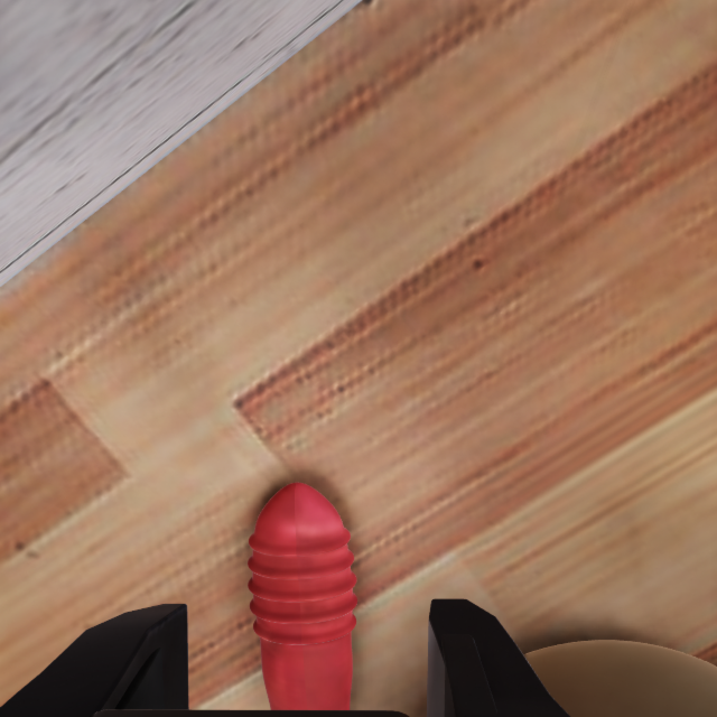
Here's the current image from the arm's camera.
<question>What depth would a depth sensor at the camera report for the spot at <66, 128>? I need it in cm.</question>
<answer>8.7</answer>
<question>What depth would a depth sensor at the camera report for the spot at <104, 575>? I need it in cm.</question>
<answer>17.6</answer>
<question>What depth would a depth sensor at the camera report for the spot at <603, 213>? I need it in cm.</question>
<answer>14.9</answer>
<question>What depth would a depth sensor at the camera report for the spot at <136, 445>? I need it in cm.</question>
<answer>16.6</answer>
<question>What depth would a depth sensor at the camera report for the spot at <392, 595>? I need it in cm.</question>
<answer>17.6</answer>
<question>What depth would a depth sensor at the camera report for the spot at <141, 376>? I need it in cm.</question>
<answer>16.1</answer>
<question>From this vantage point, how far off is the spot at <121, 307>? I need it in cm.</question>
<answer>15.7</answer>
